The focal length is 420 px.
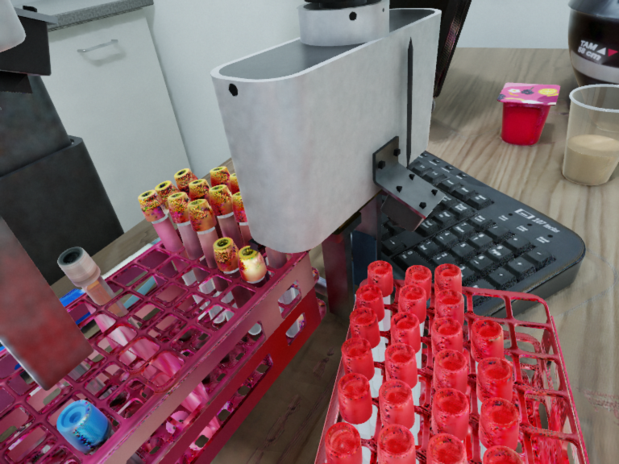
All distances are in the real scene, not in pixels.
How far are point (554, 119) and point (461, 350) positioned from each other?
0.514 metres

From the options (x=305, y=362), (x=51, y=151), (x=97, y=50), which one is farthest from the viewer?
(x=97, y=50)

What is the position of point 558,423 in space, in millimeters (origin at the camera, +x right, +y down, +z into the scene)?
(116, 89, 194)

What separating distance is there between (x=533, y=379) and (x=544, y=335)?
40 mm

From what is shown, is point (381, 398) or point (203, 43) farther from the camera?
point (203, 43)

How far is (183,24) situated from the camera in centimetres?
137.8

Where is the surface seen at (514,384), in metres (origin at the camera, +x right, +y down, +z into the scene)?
(0.094, 0.070, 0.189)

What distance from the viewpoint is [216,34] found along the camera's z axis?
133.8cm

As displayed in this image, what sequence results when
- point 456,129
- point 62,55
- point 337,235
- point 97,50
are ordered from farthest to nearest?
1. point 97,50
2. point 62,55
3. point 456,129
4. point 337,235

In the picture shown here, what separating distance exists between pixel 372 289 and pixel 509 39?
0.981 metres

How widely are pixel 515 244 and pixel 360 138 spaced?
7.33 inches

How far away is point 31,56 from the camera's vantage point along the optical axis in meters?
0.130

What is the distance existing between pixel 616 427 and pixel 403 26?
0.837ft

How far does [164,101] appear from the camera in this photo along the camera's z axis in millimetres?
1530

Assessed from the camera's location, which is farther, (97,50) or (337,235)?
(97,50)

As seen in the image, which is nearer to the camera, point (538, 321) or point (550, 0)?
point (538, 321)

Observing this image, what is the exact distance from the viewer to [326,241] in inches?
10.78

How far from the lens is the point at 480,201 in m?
0.378

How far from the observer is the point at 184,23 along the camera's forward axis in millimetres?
1374

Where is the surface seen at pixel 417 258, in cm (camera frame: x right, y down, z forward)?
(8.6, 2.1, 33.4)

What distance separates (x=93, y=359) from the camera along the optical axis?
1.032 feet

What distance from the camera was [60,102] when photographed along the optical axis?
47.28 inches

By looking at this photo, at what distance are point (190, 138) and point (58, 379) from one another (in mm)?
1631
